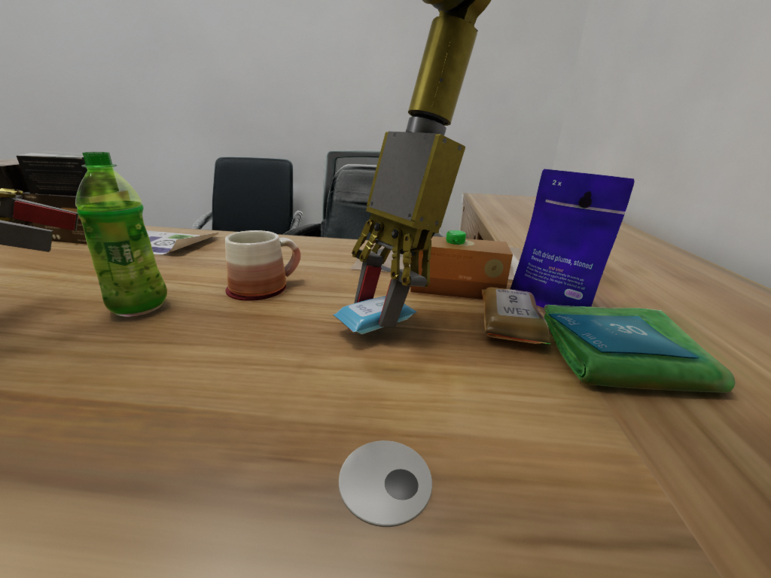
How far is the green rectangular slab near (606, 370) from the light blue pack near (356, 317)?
26.3 cm
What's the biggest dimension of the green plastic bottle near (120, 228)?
19.3 cm
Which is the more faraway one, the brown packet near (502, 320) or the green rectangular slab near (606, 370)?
the brown packet
